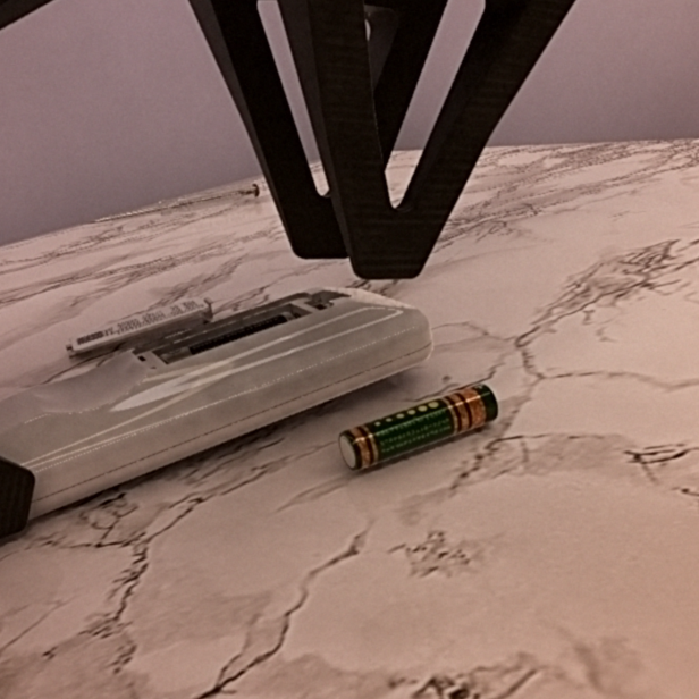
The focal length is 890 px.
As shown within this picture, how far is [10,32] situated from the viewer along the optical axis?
703 mm

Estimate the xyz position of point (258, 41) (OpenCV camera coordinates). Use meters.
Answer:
(-0.020, -0.068, 0.197)

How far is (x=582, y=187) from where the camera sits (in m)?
0.532

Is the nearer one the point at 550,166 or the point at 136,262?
the point at 136,262

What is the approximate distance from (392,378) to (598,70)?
0.580m

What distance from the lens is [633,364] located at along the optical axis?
256 millimetres

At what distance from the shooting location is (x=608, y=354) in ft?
0.873

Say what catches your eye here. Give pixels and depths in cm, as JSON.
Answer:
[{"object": "white rounded rectangular case", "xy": [134, 409], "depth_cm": 22.8}]

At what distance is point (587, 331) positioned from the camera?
288mm

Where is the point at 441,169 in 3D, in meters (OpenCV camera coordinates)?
(0.019, -0.036, 0.179)

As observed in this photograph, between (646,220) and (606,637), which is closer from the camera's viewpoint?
(606,637)

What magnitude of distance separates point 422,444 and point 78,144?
0.622 metres

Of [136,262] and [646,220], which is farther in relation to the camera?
[136,262]

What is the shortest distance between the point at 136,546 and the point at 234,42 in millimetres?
114

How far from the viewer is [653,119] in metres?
0.740

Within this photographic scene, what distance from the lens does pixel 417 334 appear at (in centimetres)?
25.5

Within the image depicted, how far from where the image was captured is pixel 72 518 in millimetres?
218

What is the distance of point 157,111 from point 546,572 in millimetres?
720
